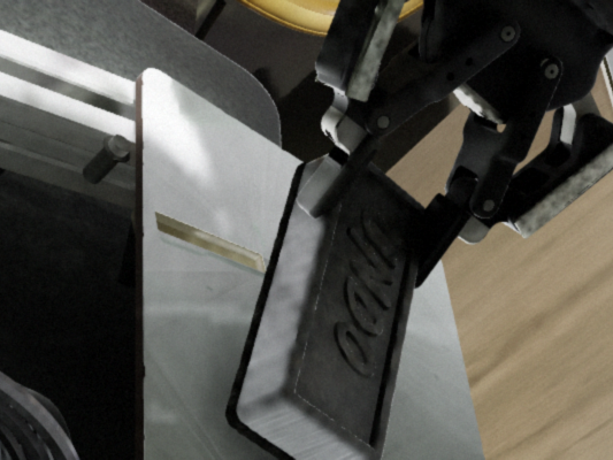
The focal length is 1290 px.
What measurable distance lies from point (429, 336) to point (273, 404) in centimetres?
20.0

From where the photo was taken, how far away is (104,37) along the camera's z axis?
707 millimetres

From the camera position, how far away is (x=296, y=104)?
2038mm

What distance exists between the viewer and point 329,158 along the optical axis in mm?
501

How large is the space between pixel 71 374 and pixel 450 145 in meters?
0.857

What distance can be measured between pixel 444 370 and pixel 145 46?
0.847 feet

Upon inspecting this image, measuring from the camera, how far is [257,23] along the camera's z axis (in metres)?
2.354

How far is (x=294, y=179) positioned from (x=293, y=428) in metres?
0.117

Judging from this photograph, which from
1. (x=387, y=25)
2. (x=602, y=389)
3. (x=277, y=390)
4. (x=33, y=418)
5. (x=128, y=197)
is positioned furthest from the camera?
(x=602, y=389)

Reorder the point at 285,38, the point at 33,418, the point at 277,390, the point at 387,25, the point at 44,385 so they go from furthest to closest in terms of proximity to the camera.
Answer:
1. the point at 285,38
2. the point at 44,385
3. the point at 387,25
4. the point at 277,390
5. the point at 33,418

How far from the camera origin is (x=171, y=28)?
0.760 metres

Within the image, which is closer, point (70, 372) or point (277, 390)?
point (277, 390)

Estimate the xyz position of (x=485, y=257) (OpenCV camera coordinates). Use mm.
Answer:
(165, 25, 1194)

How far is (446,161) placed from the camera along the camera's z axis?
4.389ft

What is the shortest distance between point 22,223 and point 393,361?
0.194 meters

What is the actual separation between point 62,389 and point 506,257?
0.694m

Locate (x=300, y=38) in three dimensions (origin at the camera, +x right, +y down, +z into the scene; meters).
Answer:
(-0.010, -0.319, 2.154)

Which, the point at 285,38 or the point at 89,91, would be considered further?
the point at 285,38

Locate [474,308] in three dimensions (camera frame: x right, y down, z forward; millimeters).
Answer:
(151, 71, 1168)

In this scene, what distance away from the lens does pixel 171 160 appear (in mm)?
548

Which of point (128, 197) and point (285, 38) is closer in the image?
point (128, 197)

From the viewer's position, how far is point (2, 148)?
21.04 inches

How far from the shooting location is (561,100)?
51.2cm
